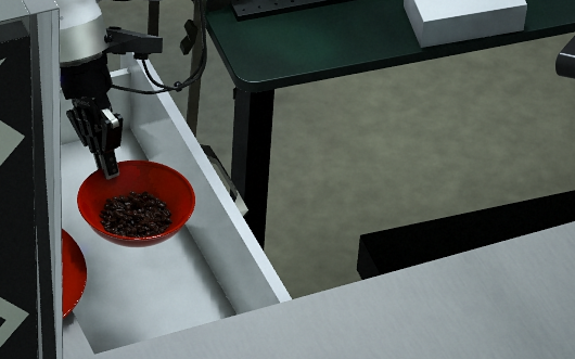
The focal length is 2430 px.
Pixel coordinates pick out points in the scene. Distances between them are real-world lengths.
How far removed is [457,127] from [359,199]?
0.302 meters

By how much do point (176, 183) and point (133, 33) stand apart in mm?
214

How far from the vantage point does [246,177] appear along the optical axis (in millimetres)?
3828

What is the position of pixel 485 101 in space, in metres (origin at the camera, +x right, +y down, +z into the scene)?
(0.407, -0.161, 4.992)

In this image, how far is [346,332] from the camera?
3.224 metres

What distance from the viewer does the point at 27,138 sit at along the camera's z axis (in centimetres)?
176.0

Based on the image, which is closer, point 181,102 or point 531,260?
point 531,260

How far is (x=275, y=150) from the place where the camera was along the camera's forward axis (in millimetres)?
4847

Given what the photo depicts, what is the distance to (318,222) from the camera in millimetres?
4701

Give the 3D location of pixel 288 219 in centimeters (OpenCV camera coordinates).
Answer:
(0.1, 7.8, 470.3)

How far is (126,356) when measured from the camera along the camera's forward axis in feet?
10.403

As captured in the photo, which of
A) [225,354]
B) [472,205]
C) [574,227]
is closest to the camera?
[225,354]

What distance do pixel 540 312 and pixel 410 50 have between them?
45.9cm

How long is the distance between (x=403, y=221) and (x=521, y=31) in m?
1.220

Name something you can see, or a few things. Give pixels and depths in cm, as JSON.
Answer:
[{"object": "red bowl", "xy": [126, 199], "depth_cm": 331.1}]

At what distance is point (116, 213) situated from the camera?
328.5cm

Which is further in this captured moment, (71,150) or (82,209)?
(71,150)

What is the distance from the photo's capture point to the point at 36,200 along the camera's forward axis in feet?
5.923
